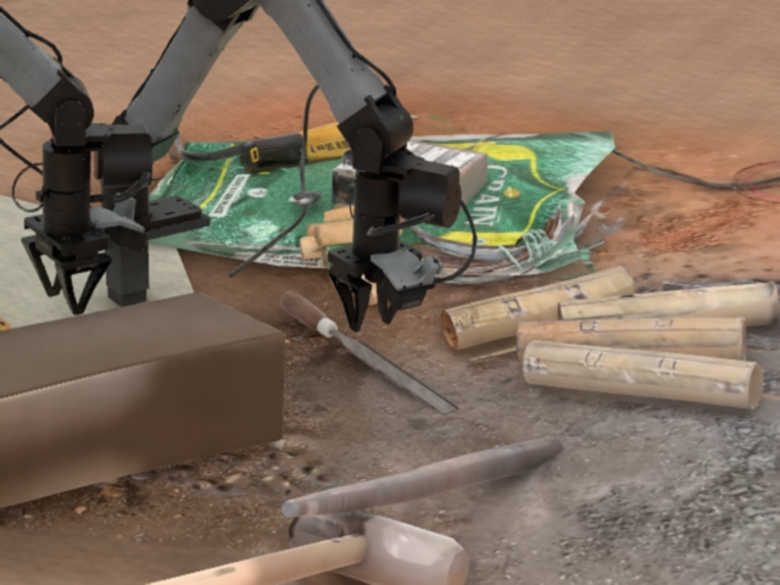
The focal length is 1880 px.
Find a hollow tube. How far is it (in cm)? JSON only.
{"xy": [686, 380], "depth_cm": 214.1}
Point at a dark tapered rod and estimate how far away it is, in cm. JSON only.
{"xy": [397, 485], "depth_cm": 192.1}
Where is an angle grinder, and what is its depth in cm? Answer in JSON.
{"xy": [268, 148], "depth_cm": 295.3}
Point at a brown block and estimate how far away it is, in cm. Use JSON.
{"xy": [123, 401], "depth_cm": 201.7}
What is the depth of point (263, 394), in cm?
212.5
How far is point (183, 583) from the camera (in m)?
1.642
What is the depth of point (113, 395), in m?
2.008
